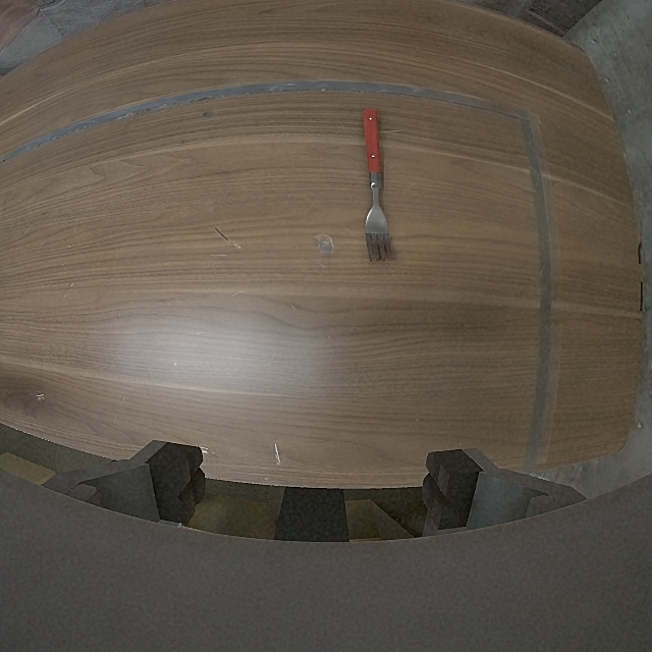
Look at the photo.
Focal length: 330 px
- distance camera to the fork located at <380, 224> (inches): 13
- depth to the spot at pixel <449, 39> (inches): 13
- d(the fork located at <380, 224>, the spot at pixel <182, 40>) (inches): 16
- distance from camera to the spot at pixel <500, 61> (inches): 13
- the spot at pixel <182, 40> camera distance (inches): 13
